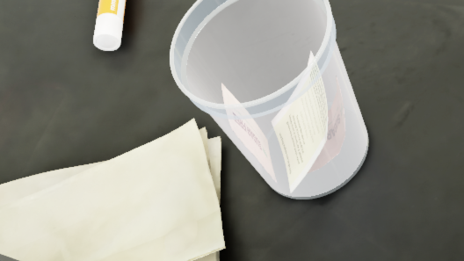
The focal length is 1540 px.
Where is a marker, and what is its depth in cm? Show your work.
Pixel: (105, 40)
Edges: (95, 23), (122, 26)
Apparent span = sqrt((122 - 95)**2 + (26 - 23)**2) = 27 px
Real span ~ 1.8 cm
Distance = focal length * real span / apparent span = 1540 * 1.8 / 27 = 102.7 cm
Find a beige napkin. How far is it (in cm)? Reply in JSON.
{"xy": [47, 232], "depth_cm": 94.2}
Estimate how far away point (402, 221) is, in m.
0.863
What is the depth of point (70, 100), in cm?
100.4
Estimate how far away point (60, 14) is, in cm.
105.0
